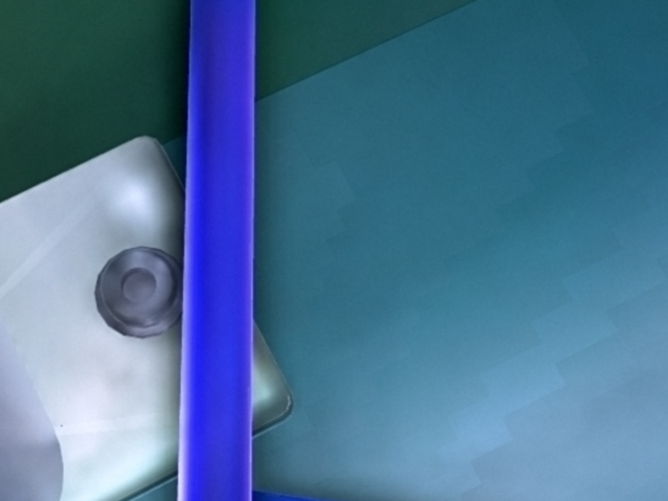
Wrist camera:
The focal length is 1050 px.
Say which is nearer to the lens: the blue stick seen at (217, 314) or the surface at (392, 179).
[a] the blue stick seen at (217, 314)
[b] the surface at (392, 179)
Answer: a
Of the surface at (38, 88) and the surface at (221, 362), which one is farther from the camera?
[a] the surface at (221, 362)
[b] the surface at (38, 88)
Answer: b
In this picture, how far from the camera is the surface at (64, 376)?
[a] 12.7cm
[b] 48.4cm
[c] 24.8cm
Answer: a
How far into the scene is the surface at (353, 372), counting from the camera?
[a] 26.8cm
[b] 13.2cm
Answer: b
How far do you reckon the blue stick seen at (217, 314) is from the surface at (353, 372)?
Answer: 2.2cm.
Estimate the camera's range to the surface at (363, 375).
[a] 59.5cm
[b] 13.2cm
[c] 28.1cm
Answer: b
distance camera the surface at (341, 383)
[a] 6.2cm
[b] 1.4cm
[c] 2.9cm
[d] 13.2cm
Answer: d
